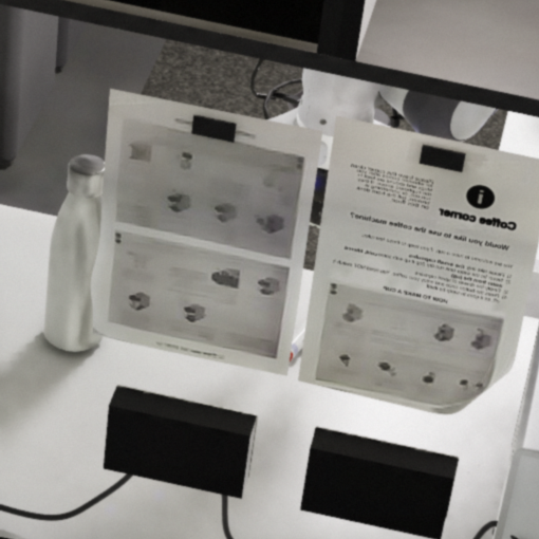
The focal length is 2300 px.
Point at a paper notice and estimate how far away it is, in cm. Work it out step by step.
Position in the image: (402, 275)
Edges: (317, 250), (528, 293)
Apparent size = sqrt((528 - 317)^2 + (293 - 250)^2) = 215 px
True size: about 20.3 cm
Distance = focal length * true size / apparent size = 2300 * 20.3 / 215 = 217.2 cm
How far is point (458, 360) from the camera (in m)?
2.220
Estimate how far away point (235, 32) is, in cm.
204.8
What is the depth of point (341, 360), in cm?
224.2
